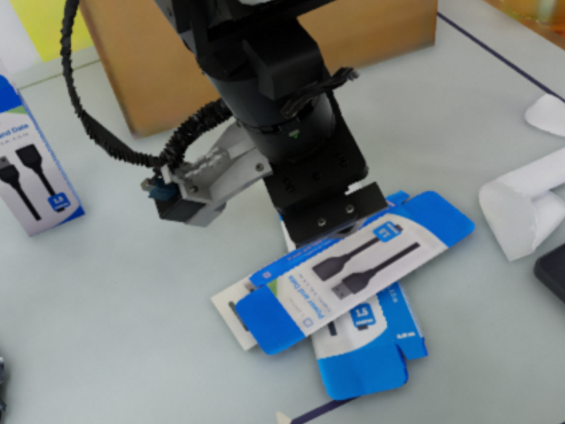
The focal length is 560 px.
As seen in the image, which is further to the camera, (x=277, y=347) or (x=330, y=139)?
(x=277, y=347)

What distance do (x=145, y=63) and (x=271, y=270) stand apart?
0.895 ft

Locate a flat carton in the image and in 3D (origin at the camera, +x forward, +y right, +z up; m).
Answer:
(367, 356), at (0.441, 0.066, -0.112)

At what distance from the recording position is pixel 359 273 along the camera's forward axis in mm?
484

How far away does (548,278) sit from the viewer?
0.463 meters

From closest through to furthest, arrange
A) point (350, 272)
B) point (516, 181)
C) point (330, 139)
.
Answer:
point (330, 139) → point (350, 272) → point (516, 181)

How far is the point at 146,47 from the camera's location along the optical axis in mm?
584

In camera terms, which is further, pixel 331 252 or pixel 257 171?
pixel 331 252

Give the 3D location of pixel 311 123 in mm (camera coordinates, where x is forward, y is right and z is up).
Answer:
(336, 17, 53)

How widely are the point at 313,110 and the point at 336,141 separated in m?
0.045

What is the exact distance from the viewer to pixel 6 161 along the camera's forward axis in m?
0.502

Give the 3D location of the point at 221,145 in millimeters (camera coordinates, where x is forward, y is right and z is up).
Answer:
(397, -44, 48)

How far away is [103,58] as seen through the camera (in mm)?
576

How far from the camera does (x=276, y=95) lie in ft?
0.891

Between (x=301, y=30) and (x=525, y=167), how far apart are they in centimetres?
34.5

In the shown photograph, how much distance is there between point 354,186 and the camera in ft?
1.842

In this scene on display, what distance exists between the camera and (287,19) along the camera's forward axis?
0.892 ft

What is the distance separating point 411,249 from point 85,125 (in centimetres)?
29.0
